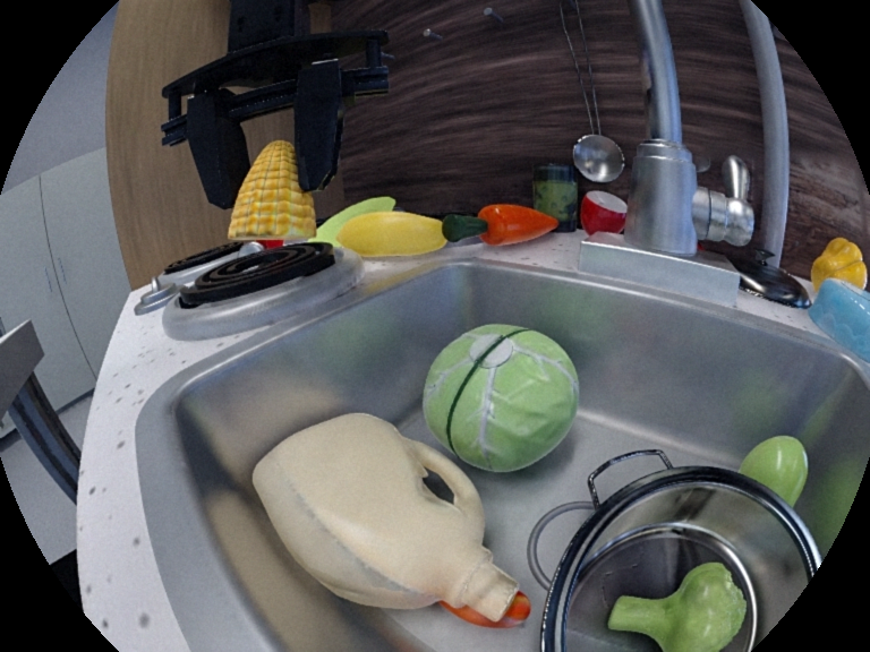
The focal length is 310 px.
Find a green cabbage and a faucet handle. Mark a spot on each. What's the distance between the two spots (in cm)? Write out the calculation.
Green cabbage: at (509, 402), depth: about 9.5 cm
Faucet handle: at (739, 216), depth: about 9.9 cm
Difference in the image plane: about 15.5 cm
Depth difference = 9.9 - 9.5 = 0.4 cm
Straight-line distance = sqrt(difference in the image plane^2 + depth difference^2) = sqrt(15.5^2 + 0.4^2) = 15.5 cm
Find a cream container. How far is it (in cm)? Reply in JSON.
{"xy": [359, 512], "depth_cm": 7.4}
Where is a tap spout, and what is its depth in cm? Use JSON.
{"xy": [668, 114], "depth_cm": 10.4}
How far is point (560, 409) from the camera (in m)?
0.10
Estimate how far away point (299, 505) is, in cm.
7.7
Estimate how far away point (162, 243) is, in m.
0.30
